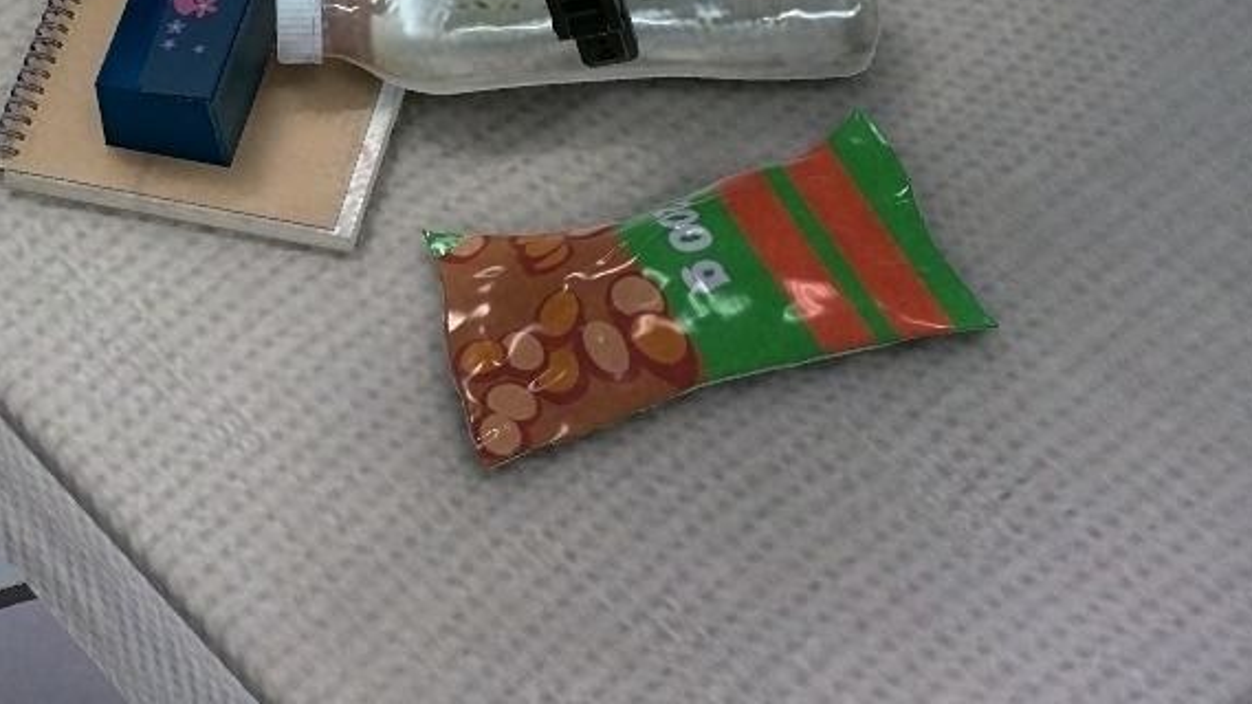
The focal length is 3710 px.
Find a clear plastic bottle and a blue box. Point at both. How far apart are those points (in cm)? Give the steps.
Clear plastic bottle: pixel (810, 27), depth: about 144.6 cm
Blue box: pixel (168, 89), depth: about 144.3 cm
Gap across the image: about 25.1 cm
Depth gap = 144.6 - 144.3 = 0.3 cm
Straight-line distance = sqrt(gap across the image^2 + depth gap^2) = sqrt(25.1^2 + 0.3^2) = 25.1 cm
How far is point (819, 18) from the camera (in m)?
1.45
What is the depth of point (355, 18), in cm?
146.1
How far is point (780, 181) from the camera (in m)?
1.41
